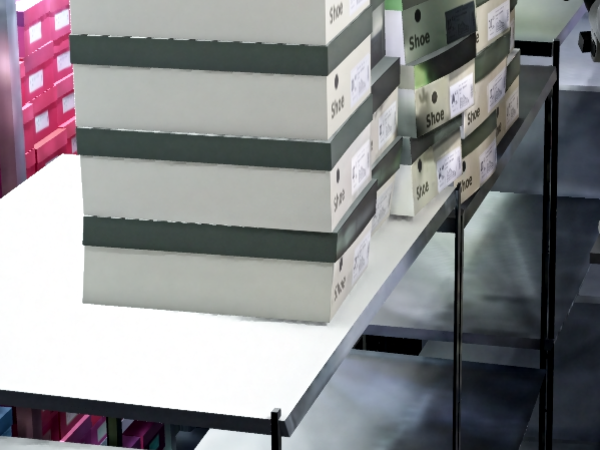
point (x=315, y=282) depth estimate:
299 centimetres
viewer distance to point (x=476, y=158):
371 centimetres
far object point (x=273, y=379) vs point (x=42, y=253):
point (x=42, y=253)
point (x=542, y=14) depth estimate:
472 centimetres
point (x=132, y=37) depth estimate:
295 centimetres
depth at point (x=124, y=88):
298 centimetres
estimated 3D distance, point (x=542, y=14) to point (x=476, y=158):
108 centimetres
